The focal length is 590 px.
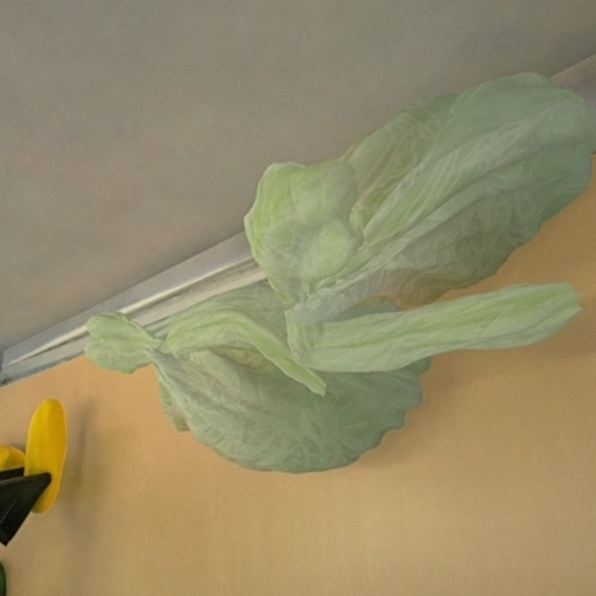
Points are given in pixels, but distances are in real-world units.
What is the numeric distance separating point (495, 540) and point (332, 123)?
300mm

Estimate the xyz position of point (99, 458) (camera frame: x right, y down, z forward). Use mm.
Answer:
(-247, 196, 735)

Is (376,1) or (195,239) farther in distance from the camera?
(195,239)

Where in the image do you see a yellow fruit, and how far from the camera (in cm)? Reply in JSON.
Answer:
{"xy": [45, 421], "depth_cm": 72.8}

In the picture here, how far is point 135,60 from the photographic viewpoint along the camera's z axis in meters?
0.359

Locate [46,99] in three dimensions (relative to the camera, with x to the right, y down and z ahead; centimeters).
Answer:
(-17.5, -13.8, 39.0)

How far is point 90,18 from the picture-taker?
1.058 feet

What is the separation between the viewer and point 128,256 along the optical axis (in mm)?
674

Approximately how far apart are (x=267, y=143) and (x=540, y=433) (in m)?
0.280

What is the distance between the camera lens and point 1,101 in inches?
15.26

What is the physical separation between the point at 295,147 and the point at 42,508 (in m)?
0.534

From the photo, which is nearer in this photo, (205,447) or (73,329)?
(205,447)

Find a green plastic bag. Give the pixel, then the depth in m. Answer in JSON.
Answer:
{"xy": [406, 183], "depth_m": 0.336}

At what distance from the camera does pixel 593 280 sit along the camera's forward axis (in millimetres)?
367

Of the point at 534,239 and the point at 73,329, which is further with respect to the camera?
the point at 73,329

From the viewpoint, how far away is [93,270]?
2.327ft

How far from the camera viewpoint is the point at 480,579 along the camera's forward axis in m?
0.384

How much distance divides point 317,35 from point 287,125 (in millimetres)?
96

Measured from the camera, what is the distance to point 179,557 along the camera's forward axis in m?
0.589
